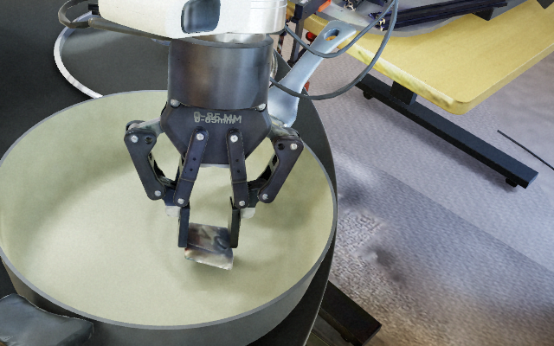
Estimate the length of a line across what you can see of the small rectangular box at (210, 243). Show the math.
True span ≈ 3.4 cm
Opposite edges: (207, 264), (214, 225)
Span in pixels = √((214 − 207)² + (264 − 225)²) = 40 px
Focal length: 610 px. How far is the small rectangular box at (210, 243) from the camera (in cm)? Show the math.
Depth = focal length × true span ÷ span in pixels = 610 × 3.4 ÷ 40 = 51.9 cm
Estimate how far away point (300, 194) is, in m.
0.571
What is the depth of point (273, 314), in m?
0.439
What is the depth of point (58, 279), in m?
0.491
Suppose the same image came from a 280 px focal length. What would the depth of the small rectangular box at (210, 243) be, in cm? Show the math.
Depth = focal length × true span ÷ span in pixels = 280 × 3.4 ÷ 40 = 23.8 cm
